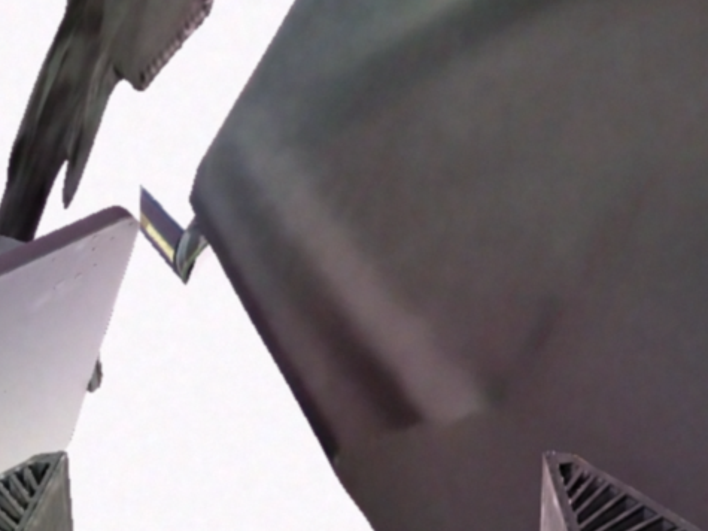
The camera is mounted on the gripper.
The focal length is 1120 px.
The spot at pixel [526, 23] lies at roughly 39.9 cm from the camera.
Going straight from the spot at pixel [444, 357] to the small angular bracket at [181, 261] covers 22.7 cm.
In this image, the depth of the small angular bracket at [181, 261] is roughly 56.7 cm.
